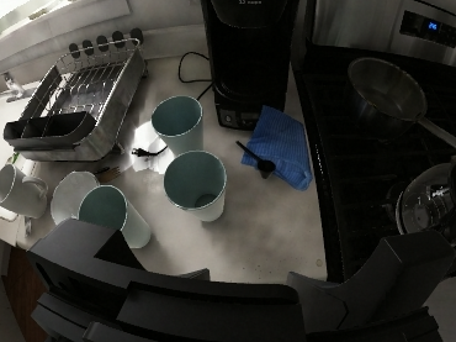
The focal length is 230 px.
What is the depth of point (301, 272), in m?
0.34
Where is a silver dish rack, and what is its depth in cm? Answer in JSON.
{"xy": [99, 99], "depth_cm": 56.1}
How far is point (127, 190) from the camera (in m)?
0.43
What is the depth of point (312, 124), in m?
0.51
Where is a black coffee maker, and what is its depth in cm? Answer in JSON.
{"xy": [234, 17], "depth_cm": 34.4}
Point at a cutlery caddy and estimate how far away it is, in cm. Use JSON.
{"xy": [27, 136], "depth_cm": 34.6}
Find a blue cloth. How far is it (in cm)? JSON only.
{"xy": [290, 141], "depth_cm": 48.8}
